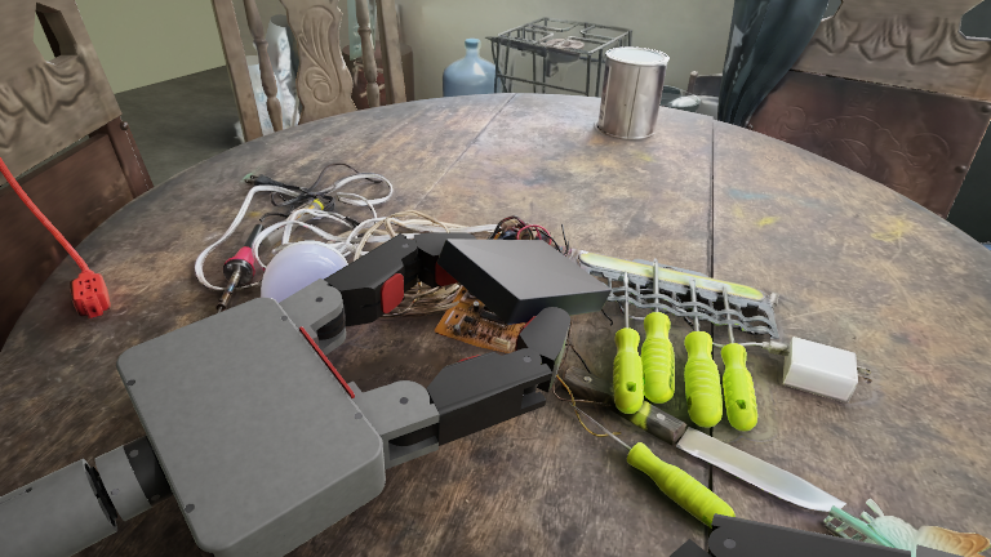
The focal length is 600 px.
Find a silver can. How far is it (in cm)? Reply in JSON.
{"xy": [629, 119], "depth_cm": 100.7}
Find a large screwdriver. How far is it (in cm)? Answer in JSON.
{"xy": [654, 342], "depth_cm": 54.1}
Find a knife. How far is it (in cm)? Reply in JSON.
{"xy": [653, 417], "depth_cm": 49.3}
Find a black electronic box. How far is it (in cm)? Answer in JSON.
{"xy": [512, 266], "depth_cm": 51.0}
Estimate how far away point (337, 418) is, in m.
0.39
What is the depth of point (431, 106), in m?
1.15
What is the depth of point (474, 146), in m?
0.99
